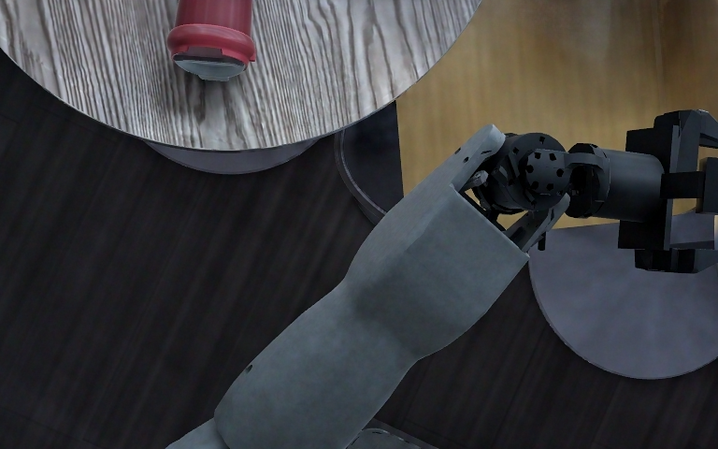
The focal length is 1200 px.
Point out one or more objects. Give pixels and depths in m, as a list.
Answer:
- red cup [200,42]: 1.131 m

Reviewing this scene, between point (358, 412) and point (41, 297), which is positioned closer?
point (358, 412)

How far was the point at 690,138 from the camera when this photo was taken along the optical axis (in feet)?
3.225

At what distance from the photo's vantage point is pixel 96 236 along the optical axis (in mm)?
2234

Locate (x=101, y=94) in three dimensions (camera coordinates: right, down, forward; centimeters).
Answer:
(-25.9, -13.0, 120.3)

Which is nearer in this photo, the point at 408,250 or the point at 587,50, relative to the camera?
the point at 408,250

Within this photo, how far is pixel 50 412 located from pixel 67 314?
0.184m

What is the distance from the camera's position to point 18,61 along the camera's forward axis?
1196mm

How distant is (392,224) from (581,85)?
67.9cm

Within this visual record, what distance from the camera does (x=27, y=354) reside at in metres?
2.213

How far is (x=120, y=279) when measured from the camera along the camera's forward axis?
2.236 metres

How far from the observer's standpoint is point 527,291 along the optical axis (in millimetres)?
2322

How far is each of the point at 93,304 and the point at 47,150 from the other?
300 millimetres

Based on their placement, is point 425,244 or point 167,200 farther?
point 167,200

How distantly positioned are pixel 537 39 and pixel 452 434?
977 millimetres

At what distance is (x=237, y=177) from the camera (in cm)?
226.8

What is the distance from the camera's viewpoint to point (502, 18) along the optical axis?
1561mm

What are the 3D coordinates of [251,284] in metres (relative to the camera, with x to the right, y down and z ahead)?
(-0.203, 0.114, 2.263)
